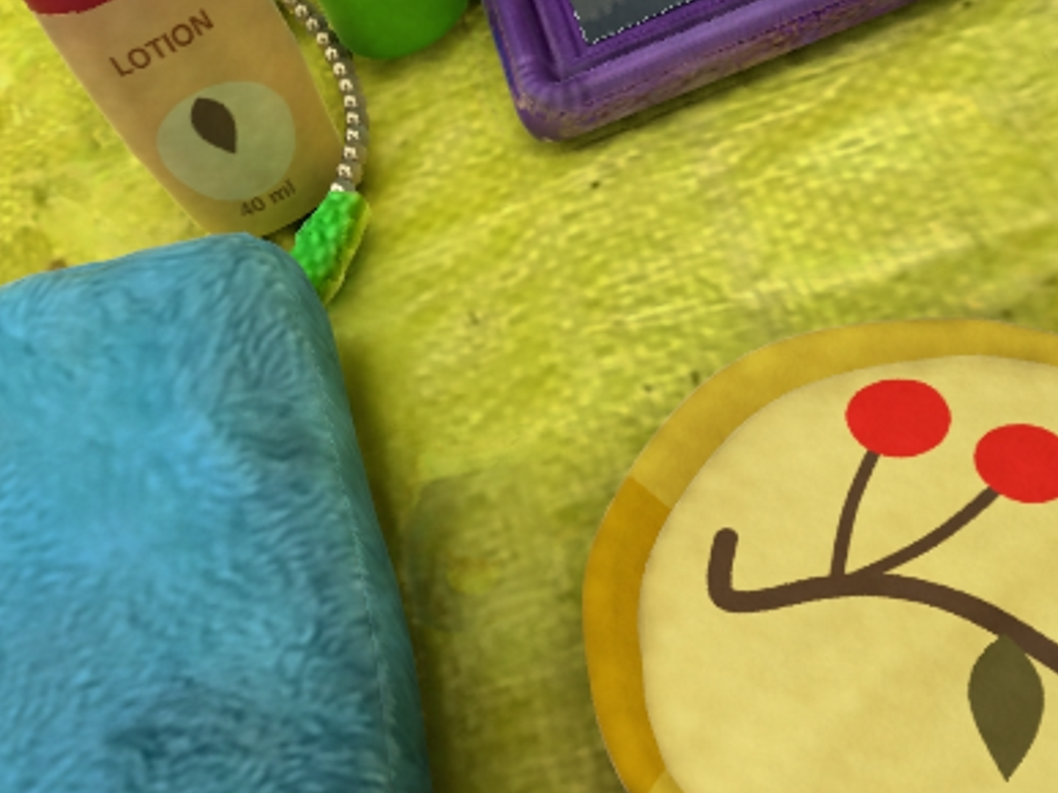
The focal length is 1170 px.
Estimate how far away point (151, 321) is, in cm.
18.6
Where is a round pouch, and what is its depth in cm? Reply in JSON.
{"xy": [909, 736], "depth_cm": 14.5}
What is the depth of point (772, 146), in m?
0.22
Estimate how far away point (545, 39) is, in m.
0.23
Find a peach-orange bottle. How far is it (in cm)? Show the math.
Location: (236, 127)
Endpoints: (123, 140), (294, 36)
Size in pixels = sqrt((294 - 123)**2 + (140 - 36)**2) = 200 px
Real size ~ 3.8 cm
Distance from the camera = focal length * real size / size in pixels = 1170 * 3.8 / 200 = 22.2 cm
